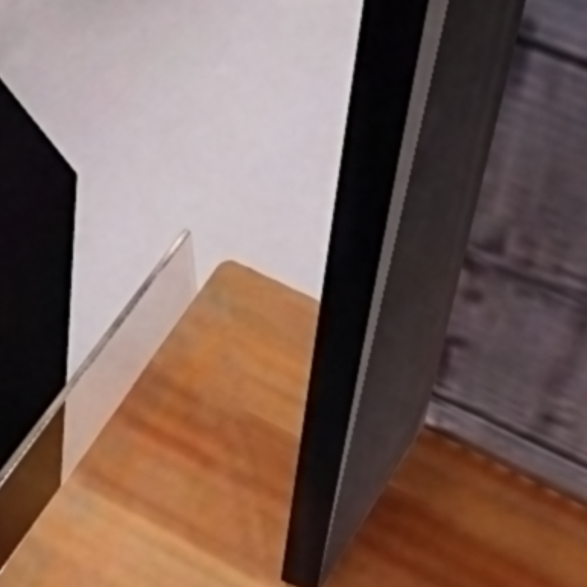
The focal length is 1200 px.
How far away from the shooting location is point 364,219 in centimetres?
13.1

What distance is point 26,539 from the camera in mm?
245

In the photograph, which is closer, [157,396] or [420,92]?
[420,92]

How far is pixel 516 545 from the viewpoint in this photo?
0.24m

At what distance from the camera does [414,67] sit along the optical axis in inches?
4.27

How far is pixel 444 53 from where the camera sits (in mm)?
131

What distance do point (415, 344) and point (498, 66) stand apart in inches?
2.39

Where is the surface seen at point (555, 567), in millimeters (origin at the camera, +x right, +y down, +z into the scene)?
(52, 54, 242)

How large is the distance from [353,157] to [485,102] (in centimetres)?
4.4

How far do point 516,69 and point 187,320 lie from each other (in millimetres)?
128

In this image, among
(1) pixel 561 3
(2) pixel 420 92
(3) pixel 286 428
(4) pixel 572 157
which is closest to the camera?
(2) pixel 420 92

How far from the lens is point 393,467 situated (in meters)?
0.25

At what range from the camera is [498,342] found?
218mm

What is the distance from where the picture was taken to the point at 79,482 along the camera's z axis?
0.25m

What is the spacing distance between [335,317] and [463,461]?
113mm

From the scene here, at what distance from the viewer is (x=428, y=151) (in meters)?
0.15

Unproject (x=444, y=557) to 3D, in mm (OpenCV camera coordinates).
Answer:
(30, 52, 243)

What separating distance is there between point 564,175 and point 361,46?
7.4cm

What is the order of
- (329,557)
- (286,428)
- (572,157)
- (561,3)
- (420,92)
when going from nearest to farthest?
(420,92), (561,3), (572,157), (329,557), (286,428)

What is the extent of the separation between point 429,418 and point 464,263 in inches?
2.31

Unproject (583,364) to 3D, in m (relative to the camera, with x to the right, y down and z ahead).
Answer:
(0.051, 0.012, 0.210)

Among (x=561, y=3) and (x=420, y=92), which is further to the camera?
(x=561, y=3)

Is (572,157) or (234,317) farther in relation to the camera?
(234,317)
